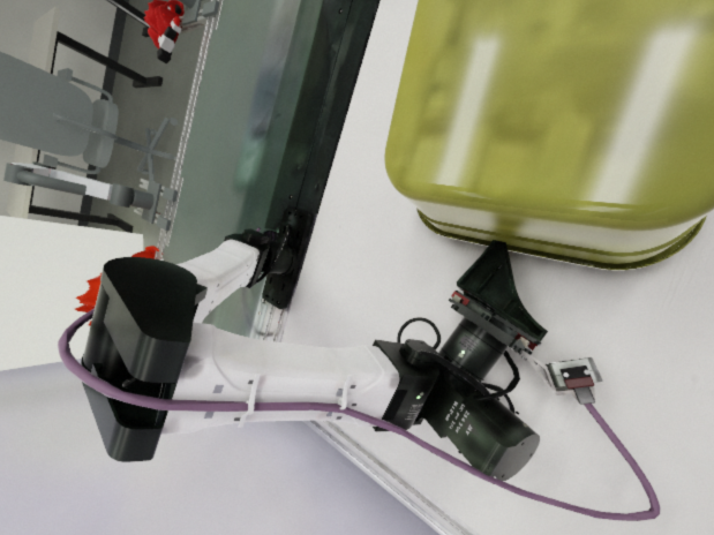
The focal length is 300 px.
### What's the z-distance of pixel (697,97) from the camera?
Approx. 0.178 m

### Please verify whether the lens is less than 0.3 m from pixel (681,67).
Yes

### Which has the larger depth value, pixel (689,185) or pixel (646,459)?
Pixel (646,459)

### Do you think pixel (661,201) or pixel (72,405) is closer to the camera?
Pixel (661,201)

